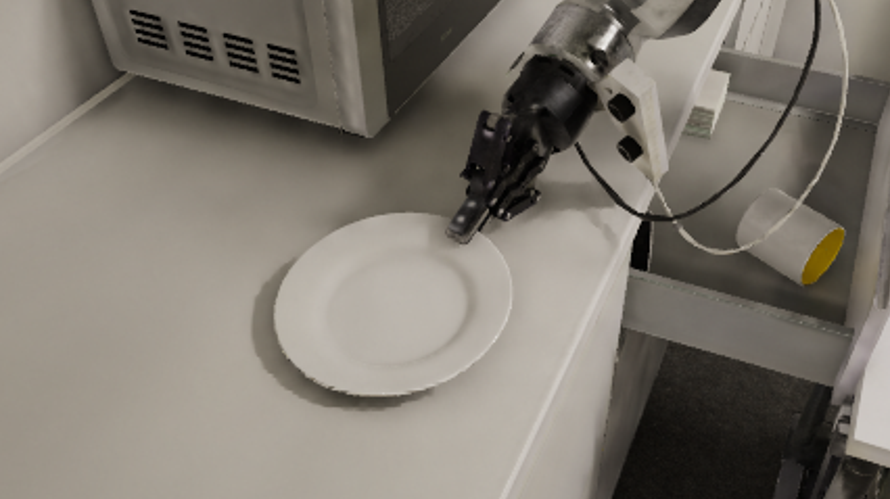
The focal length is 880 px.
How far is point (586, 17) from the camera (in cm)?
74.5
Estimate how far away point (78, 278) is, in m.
0.731
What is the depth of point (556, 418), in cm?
74.4
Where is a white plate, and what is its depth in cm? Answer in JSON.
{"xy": [352, 305], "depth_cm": 70.8}
